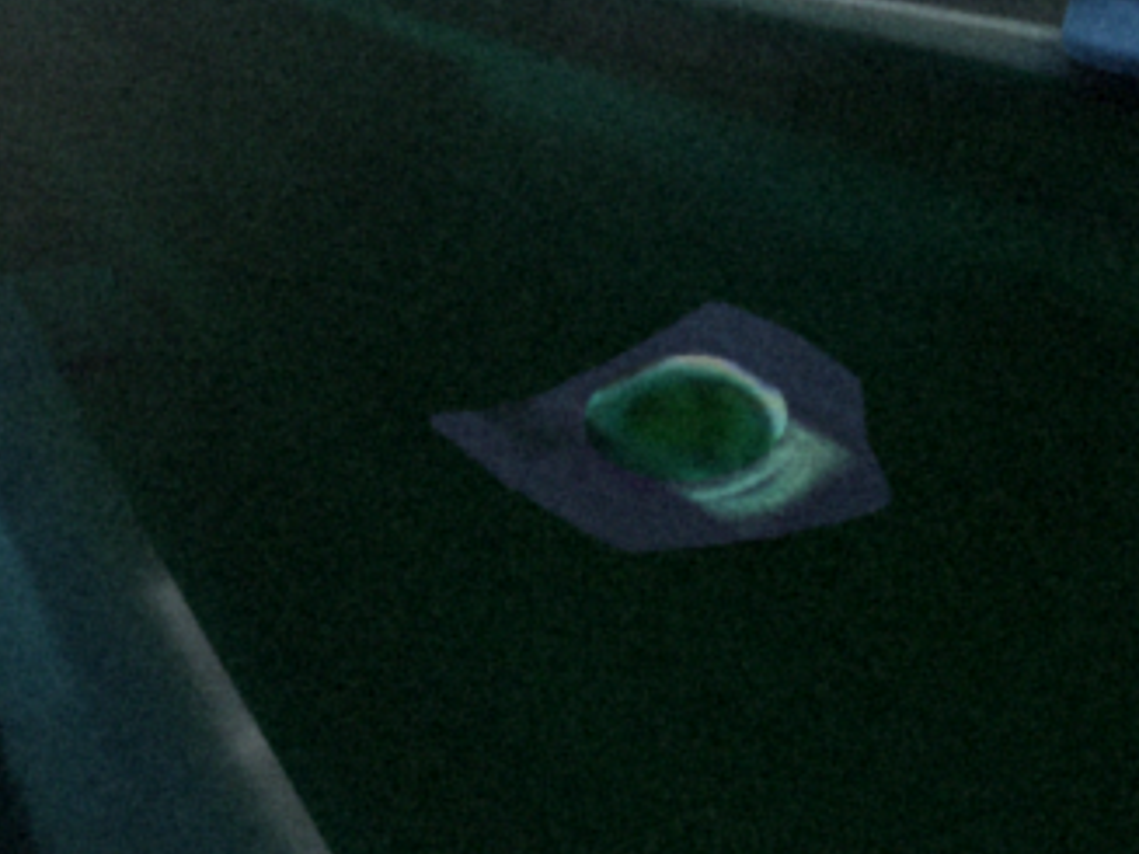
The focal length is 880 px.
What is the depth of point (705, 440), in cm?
16.9
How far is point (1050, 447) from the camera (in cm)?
16.0
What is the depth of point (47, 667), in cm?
15.8
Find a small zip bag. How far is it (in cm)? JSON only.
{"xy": [771, 447], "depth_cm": 16.5}
